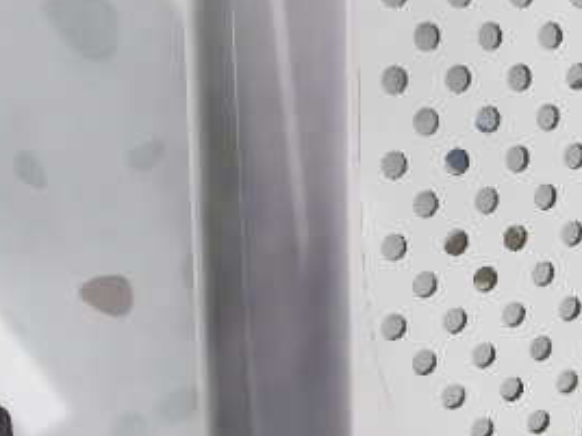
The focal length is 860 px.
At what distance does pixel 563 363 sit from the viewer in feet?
0.654

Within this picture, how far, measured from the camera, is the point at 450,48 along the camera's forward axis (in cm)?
17.9

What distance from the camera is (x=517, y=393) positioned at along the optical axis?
0.199m

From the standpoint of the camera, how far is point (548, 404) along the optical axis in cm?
20.0

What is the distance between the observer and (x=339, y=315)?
7.1 cm

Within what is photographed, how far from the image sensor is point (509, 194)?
0.188 m

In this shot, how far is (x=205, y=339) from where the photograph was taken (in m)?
0.070

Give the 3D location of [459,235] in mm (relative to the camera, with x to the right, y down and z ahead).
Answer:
(37, 4, 190)

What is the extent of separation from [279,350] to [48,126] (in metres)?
0.107

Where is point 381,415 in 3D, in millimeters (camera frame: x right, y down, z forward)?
(20, 43, 189)

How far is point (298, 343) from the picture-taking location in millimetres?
70

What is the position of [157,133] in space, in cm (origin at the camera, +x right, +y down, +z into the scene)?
(-2.6, -1.7, 16.8)

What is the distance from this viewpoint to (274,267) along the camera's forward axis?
6.8cm
